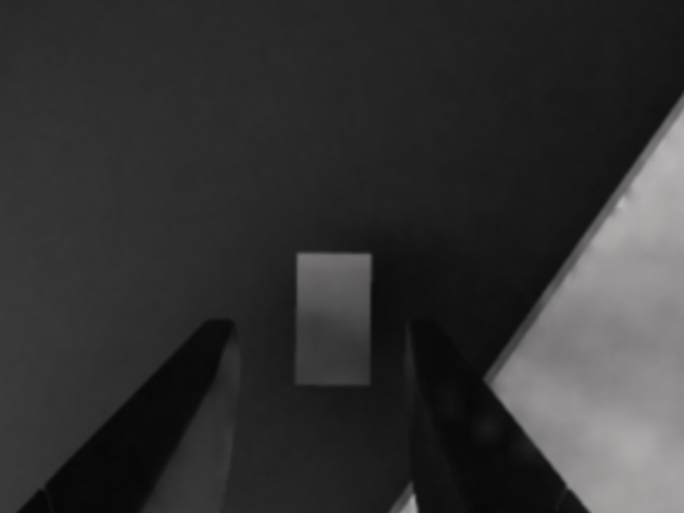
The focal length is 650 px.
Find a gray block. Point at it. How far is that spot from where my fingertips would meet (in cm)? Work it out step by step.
Where the fingertips would meet: at (322, 346), depth ~ 9.7 cm
Gray block: at (338, 276), depth ~ 10.4 cm
Ahead = object depth - fingertip depth = 10.4 - 9.7 = 0.7 cm
Right of the fingertips ~ 0.2 cm
Down from the fingertips ~ -1.0 cm
Straight-line distance = sqrt(ahead**2 + right**2 + down**2) = sqrt(0.7**2 + 0.2**2 + (-1.0)**2) = 1.2 cm
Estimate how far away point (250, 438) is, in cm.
12.9
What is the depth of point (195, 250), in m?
0.131
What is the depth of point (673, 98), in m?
0.132
